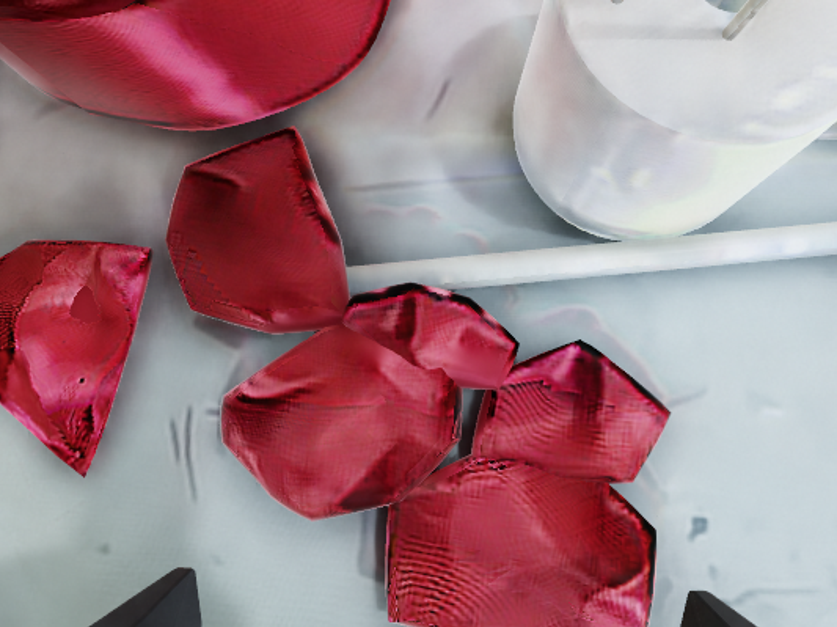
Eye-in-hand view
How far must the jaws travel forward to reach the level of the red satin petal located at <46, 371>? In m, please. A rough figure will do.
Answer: About 0.05 metres along the axis.
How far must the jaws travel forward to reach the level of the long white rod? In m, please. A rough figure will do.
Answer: About 0.06 metres along the axis.
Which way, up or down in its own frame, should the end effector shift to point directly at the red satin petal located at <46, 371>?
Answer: It's up in the gripper's frame.
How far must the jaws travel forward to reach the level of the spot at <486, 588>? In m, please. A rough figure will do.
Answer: About 0.02 metres along the axis.
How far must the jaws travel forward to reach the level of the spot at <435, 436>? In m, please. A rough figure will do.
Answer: About 0.03 metres along the axis.
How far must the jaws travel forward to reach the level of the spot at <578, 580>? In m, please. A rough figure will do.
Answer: About 0.02 metres along the axis.
